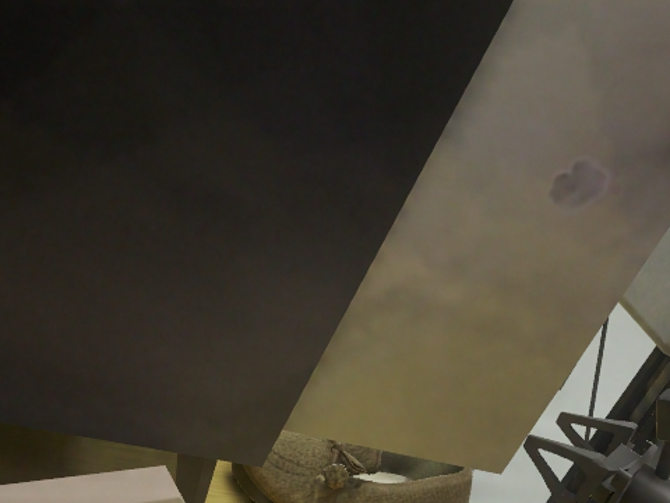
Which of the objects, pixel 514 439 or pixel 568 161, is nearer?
pixel 568 161

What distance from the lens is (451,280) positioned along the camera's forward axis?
690 millimetres

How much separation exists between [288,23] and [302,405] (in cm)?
32.4

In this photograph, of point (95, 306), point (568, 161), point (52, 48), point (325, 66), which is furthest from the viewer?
point (568, 161)

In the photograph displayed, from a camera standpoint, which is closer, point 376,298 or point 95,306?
point 95,306

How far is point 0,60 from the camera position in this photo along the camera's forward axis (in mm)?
504

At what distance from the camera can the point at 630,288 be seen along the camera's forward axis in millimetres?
1212

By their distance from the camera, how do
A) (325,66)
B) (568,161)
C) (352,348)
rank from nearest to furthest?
(325,66)
(568,161)
(352,348)

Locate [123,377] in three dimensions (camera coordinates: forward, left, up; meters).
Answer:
(0.633, 0.150, -0.089)

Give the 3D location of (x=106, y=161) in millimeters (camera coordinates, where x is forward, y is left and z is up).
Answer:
(548, 140, 55)

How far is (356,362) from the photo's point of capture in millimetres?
711

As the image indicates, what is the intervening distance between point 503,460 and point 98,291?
41.2cm

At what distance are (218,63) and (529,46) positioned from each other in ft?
0.71

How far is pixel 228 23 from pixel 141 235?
0.492 feet

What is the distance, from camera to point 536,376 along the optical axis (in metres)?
0.76

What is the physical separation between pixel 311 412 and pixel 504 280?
7.51 inches

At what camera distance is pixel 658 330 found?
3.765ft

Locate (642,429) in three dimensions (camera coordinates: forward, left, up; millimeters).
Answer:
(1279, -450, -261)

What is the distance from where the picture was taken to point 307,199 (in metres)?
0.59

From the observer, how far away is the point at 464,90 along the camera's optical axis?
580 mm

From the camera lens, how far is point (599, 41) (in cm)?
61.2

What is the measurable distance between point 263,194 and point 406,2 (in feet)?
0.50

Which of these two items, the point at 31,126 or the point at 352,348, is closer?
the point at 31,126
